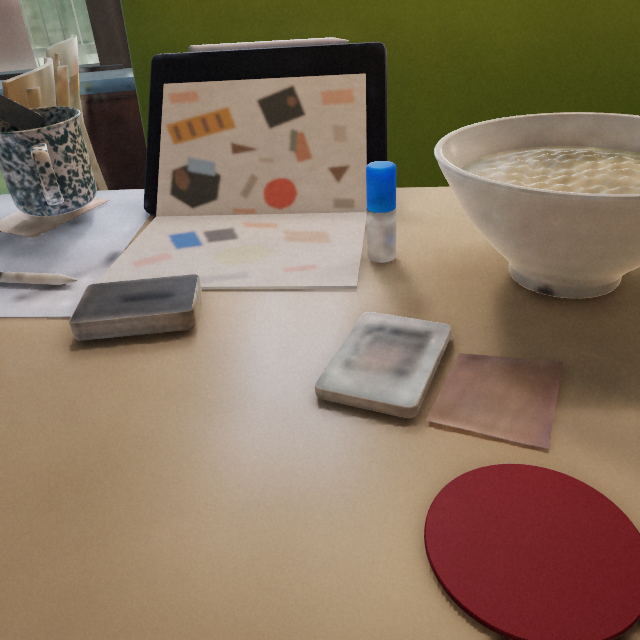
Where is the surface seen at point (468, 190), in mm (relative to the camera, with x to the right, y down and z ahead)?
(96, -84, 388)

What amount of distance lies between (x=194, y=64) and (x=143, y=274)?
0.27 metres

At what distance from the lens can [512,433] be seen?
12.45 inches

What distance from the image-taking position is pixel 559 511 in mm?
269

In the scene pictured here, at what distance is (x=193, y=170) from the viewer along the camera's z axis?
61.7 cm

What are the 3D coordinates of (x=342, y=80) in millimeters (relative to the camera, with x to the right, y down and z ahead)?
(23, -246, 615)

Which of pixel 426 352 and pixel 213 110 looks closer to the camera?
pixel 426 352

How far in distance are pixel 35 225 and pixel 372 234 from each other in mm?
361

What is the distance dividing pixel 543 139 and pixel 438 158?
14.3cm

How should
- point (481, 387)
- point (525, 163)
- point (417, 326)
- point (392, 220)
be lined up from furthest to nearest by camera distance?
point (392, 220) → point (525, 163) → point (417, 326) → point (481, 387)

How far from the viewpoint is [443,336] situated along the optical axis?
0.39 m

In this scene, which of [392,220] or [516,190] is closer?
[516,190]

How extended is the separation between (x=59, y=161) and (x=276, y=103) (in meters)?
0.22

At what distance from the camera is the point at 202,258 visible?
1.718ft

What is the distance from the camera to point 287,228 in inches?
22.35

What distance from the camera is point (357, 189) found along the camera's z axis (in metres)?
0.59

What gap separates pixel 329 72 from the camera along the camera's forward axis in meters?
0.62

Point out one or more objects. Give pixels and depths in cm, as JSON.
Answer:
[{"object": "black tablet", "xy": [294, 59], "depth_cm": 62.9}, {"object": "flat pink rectangle", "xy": [468, 389], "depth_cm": 34.9}, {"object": "flat whitish box", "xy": [407, 364], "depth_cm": 36.3}, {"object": "open booklet", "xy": [261, 142], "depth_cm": 61.4}, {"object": "white bowl", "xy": [567, 232], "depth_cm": 36.1}]
